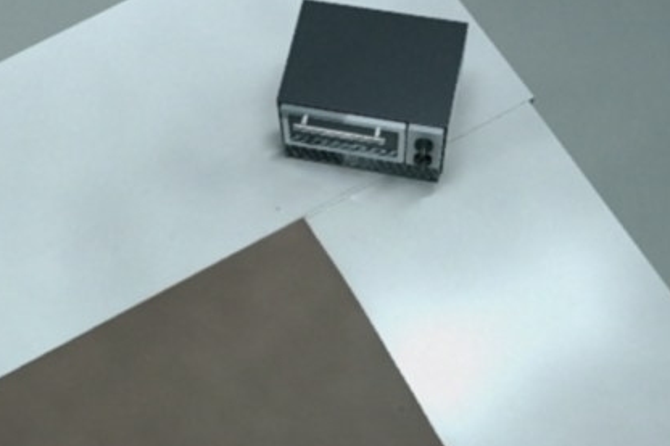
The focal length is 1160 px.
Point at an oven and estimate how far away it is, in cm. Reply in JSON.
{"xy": [366, 105], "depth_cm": 194.7}
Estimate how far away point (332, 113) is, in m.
1.950
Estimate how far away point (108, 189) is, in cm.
213.9
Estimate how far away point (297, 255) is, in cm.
205.0
